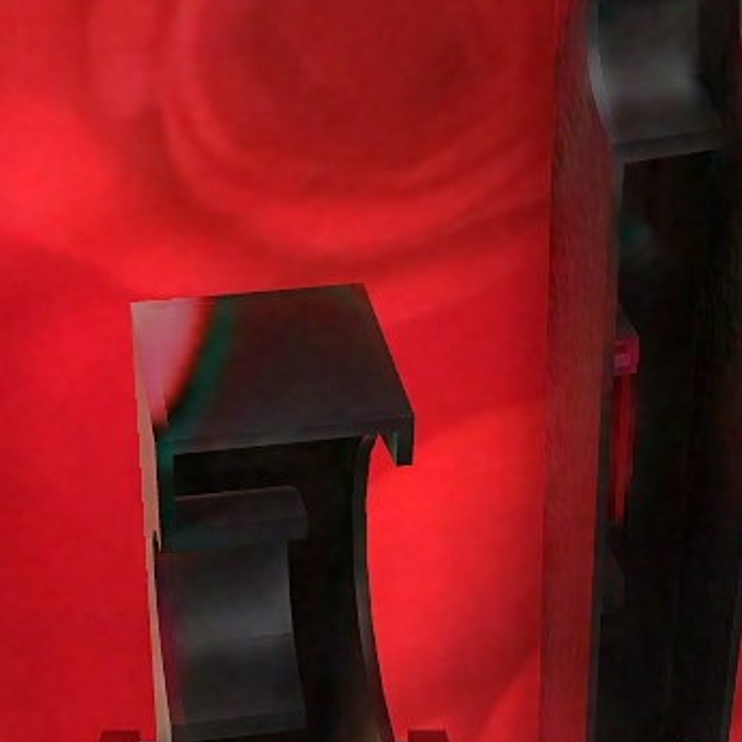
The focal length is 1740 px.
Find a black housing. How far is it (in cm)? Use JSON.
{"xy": [217, 526], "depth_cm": 16.2}
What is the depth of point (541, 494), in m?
0.271
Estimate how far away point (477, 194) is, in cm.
23.7
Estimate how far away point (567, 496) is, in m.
0.256
